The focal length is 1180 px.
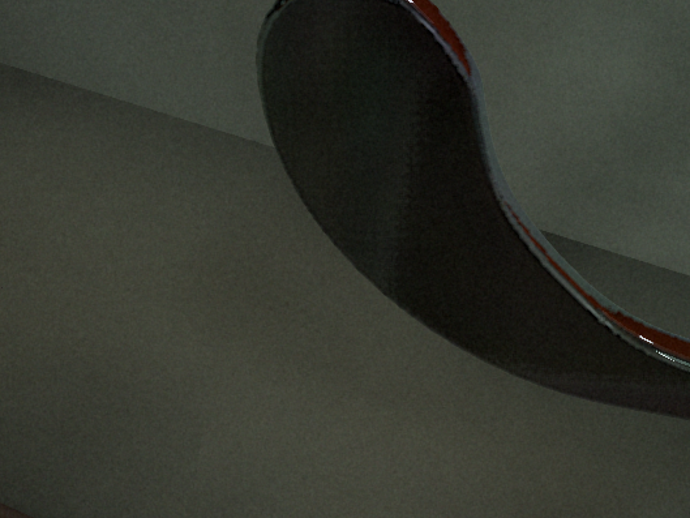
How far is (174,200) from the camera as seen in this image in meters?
0.29

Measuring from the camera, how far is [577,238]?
273 millimetres

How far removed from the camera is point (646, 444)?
0.732 ft

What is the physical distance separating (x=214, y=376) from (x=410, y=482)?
47 mm

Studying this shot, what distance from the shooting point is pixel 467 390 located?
0.771 ft

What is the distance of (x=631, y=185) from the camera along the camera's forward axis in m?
0.26

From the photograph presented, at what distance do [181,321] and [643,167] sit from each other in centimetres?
10.5

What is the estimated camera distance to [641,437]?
22.4 centimetres

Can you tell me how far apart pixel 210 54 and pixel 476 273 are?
0.539 feet

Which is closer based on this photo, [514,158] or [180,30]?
[514,158]

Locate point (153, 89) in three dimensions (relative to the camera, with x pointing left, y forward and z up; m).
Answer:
(0.049, 0.314, 0.044)

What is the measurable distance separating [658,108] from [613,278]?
4.1 cm

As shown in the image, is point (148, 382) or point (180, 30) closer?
point (148, 382)

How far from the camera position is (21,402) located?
0.23 metres

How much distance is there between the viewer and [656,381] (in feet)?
0.49

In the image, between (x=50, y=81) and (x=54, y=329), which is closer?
(x=54, y=329)

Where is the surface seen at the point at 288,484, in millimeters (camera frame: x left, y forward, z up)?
(10, 216, -41)
